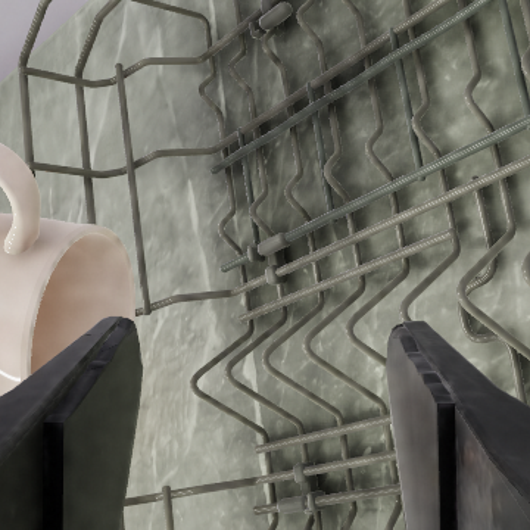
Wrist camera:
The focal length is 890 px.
**Question:** Is the dark wire dish rack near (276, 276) positioned less than 50 cm from the arm's fingertips?
**Answer:** Yes.

**Question:** Is point (511, 184) positioned less than 10 cm from the arm's fingertips?
**Answer:** No.

